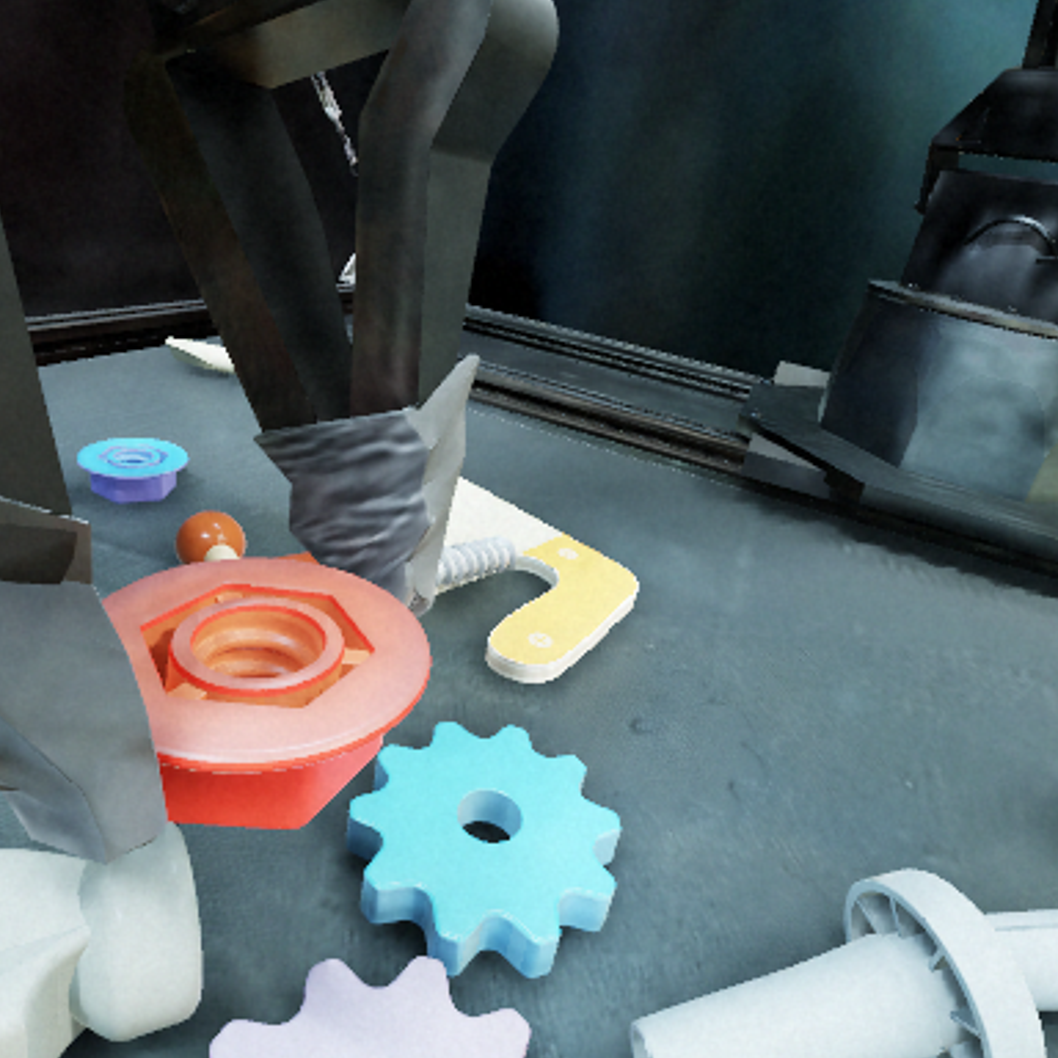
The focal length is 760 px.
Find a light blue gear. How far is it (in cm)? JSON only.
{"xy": [406, 833], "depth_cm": 14.2}
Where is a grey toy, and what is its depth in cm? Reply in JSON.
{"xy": [929, 957], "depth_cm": 11.9}
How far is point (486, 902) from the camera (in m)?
0.132
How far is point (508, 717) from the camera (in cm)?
19.1
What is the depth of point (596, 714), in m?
0.198
